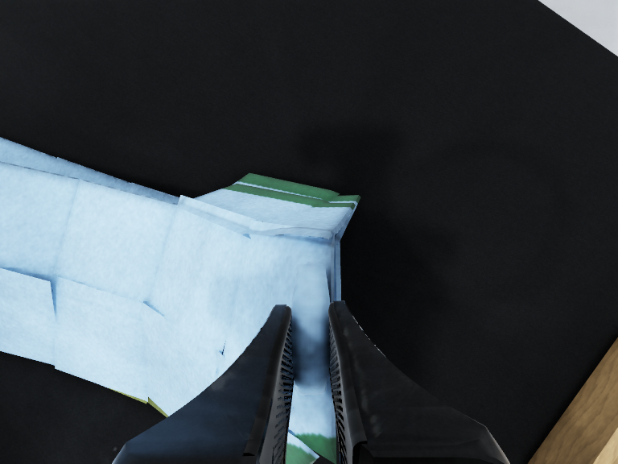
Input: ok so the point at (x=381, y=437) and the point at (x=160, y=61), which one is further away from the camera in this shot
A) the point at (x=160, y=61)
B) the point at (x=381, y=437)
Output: A) the point at (x=160, y=61)
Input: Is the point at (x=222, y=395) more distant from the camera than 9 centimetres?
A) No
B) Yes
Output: A) No
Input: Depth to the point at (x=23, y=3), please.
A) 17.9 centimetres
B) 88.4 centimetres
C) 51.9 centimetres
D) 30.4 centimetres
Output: D) 30.4 centimetres
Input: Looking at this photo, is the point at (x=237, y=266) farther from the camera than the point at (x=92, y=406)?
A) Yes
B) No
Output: B) No
